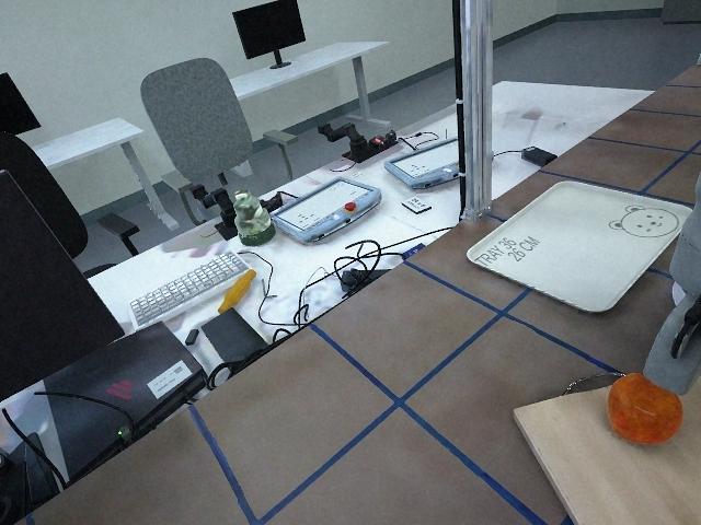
What depth does the camera see the orange @ (x=644, y=418) at (metres)?
0.442
Compare the depth of the white tray @ (x=572, y=235) and the golden-yellow faceted cylinder @ (x=239, y=292); which is closer to the camera?
white tray
need distance the white tray @ (x=572, y=235) to the golden-yellow faceted cylinder @ (x=239, y=292)
Give it in metres.
0.736
Who is nearer to the camera, the keyboard @ (x=211, y=277) or the spot at (x=669, y=417)?
spot at (x=669, y=417)
Tell me how far into the scene the spot at (x=518, y=441) sits, measured from the camera. Give it in metres.
0.522
